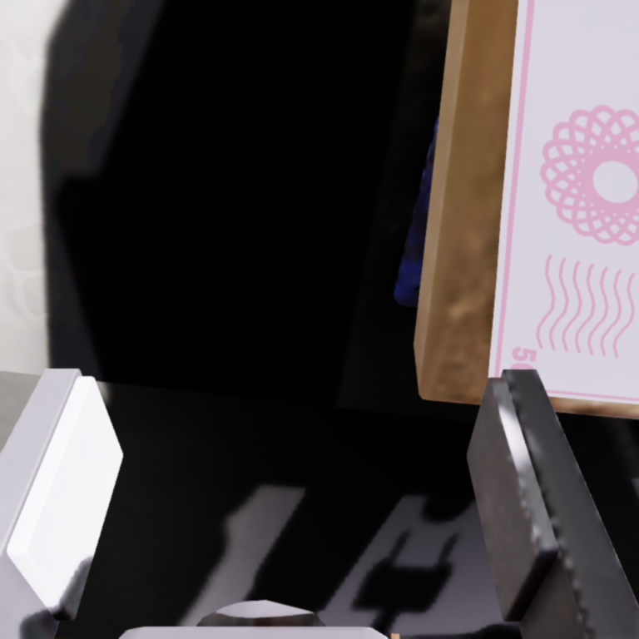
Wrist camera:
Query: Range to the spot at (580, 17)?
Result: 0.150 metres
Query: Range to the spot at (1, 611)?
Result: 0.088 metres
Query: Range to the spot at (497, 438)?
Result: 0.110 metres
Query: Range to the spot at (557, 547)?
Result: 0.089 metres
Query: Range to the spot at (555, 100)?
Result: 0.164 metres
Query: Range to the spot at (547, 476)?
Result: 0.098 metres
